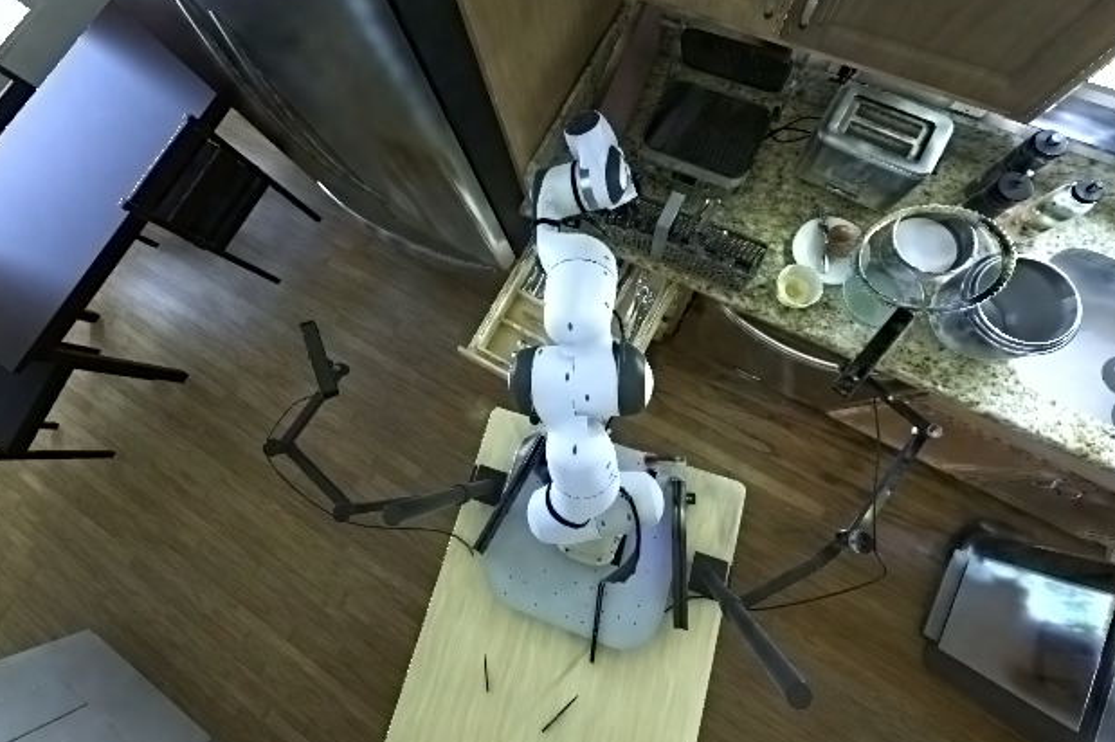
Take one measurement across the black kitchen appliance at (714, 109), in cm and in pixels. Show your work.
True size: about 29.4 cm
Opposite edges: (662, 92), (768, 127)
Apparent size = sqrt((768 - 662)^2 + (127 - 92)^2) = 112 px
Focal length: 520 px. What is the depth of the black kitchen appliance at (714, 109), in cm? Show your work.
Depth = focal length * true size / apparent size = 520 * 29.4 / 112 = 136.5 cm
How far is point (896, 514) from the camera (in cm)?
195.4
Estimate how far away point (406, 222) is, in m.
1.768
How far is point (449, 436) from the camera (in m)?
2.263
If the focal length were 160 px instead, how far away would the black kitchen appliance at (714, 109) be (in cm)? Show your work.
Depth = focal length * true size / apparent size = 160 * 29.4 / 112 = 42.0 cm
